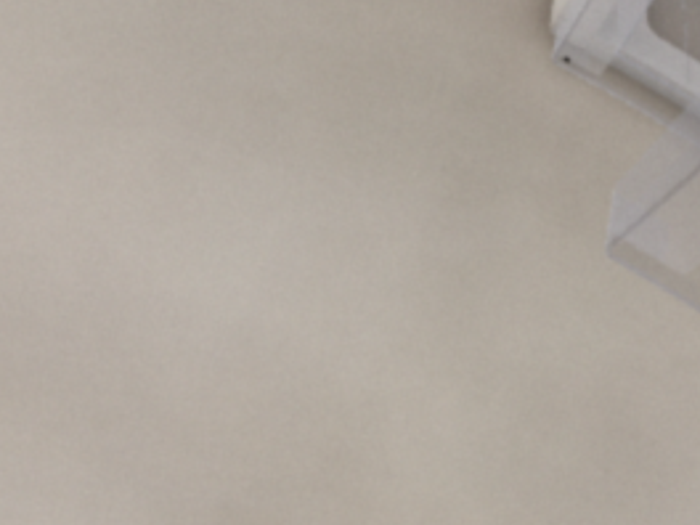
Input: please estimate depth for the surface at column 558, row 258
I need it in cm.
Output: 22.4
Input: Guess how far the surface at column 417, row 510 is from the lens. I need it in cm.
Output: 17.9
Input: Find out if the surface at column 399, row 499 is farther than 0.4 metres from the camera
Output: Nope.
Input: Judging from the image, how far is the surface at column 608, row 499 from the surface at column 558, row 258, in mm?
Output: 79
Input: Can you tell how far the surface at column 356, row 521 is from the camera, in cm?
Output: 17.4
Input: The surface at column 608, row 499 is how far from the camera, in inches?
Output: 7.6
